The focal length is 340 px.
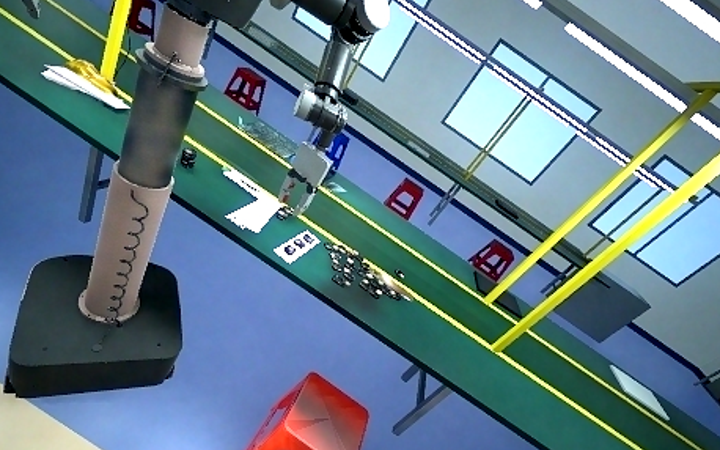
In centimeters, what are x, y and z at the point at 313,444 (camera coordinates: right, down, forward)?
(-15.1, 70.7, 105.1)

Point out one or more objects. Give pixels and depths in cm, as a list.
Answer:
- clear plastic packaging (272, 137): 199.1 cm
- red plastic stool (327, 436): 109.6 cm

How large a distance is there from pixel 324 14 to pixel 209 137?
0.925 m

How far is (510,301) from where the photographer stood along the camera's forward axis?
1.976 m

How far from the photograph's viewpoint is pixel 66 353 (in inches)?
41.26

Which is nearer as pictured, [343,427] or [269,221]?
[343,427]

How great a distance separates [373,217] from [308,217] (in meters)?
0.484

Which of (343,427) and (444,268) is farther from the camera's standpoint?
(444,268)

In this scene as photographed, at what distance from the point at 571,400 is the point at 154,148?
1.872 meters

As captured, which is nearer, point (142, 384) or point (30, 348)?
point (30, 348)

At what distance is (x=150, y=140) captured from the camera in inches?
35.36

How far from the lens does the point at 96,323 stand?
1170mm

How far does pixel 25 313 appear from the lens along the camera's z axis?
1074mm

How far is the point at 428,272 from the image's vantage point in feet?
5.683

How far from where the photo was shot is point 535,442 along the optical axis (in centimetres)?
115.8

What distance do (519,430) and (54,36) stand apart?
97.82 inches

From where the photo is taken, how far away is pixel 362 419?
3.999 feet

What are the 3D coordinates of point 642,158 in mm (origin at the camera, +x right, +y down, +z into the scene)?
(1133, -259, 1445)
